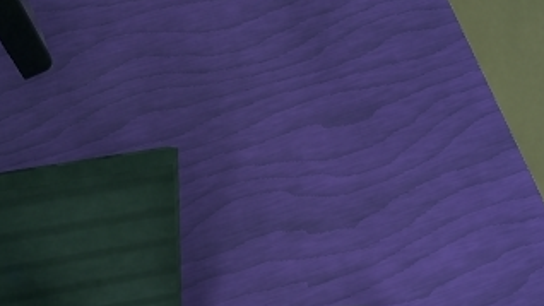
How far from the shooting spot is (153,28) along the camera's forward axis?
0.17 meters

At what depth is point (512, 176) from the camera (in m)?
0.18

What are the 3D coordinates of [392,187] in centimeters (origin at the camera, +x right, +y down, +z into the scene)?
(2.7, 0.8, 17.8)

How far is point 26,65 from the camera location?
135 millimetres

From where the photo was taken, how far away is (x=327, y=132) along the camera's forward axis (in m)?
0.18

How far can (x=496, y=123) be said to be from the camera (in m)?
0.19

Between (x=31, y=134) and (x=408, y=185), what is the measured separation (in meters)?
0.09

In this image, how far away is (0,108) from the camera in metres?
0.16

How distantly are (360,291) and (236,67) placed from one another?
57mm

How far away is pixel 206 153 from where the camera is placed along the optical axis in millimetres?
170

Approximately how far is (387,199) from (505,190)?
0.03m

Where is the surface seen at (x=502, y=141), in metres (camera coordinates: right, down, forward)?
(0.053, -0.003, 0.186)

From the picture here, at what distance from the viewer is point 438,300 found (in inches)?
6.90

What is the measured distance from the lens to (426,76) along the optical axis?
18.5cm

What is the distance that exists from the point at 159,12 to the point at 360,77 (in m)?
0.05

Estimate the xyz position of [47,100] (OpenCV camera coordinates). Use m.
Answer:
(-0.051, -0.012, 0.165)

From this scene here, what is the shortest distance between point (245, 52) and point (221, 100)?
13 mm

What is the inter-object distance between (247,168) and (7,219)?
0.241ft
